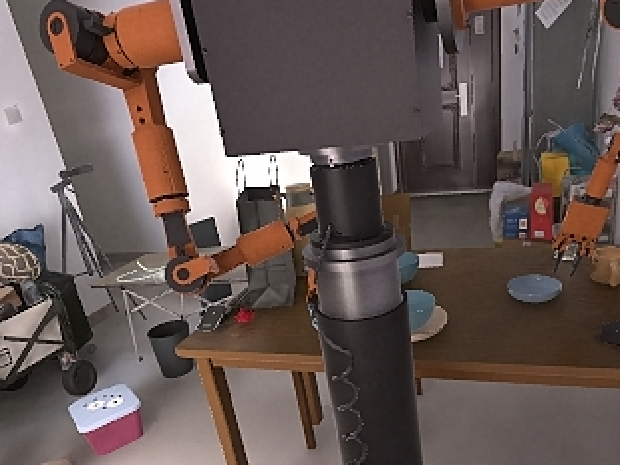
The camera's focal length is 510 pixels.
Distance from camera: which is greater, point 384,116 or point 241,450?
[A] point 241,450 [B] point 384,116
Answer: A
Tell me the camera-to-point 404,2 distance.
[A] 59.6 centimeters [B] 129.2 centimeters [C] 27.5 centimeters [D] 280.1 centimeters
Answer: A
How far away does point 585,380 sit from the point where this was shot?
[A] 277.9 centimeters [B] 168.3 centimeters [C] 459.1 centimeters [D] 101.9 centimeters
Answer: D
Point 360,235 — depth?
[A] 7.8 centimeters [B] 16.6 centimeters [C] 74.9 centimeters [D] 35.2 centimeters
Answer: C
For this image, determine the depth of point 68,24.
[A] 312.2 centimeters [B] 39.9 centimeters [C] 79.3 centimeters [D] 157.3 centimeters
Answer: C
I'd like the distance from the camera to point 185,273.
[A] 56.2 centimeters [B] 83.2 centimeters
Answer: B
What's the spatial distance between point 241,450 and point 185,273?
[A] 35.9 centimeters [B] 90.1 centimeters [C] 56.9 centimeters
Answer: B
